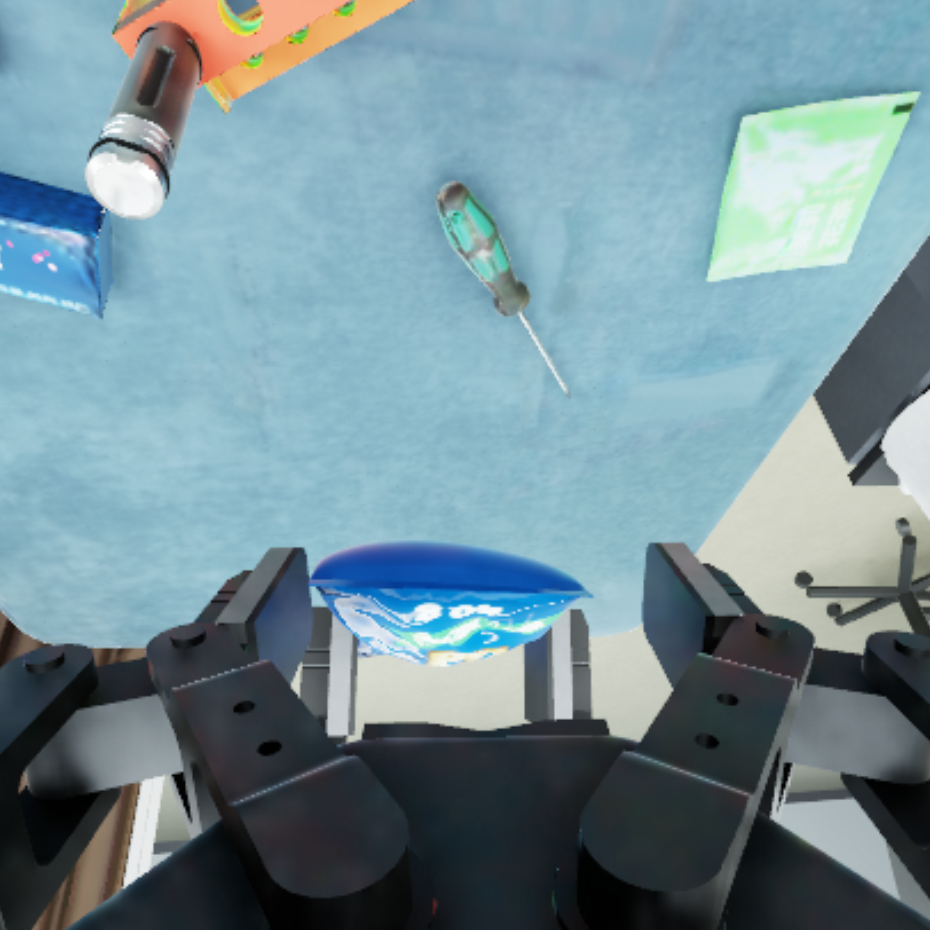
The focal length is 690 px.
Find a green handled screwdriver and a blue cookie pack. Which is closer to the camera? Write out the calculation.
Green handled screwdriver: at (463, 234), depth ≈ 36.2 cm
Blue cookie pack: at (429, 610), depth ≈ 13.4 cm
Comparison: 13.4 < 36.2
Answer: blue cookie pack
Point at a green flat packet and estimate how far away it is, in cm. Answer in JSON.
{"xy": [837, 168], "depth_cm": 36.7}
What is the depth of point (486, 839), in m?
0.069
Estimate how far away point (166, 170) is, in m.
0.172
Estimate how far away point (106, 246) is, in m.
0.359
